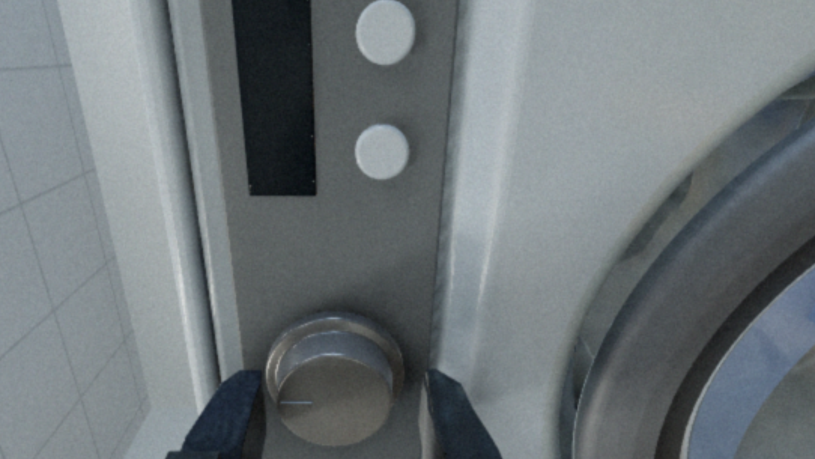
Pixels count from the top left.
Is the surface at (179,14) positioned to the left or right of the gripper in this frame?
Left
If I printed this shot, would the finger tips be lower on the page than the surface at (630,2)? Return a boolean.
True
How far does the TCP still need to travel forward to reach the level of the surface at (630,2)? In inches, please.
0.2 in
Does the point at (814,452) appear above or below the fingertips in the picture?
Below
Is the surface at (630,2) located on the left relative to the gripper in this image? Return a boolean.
False
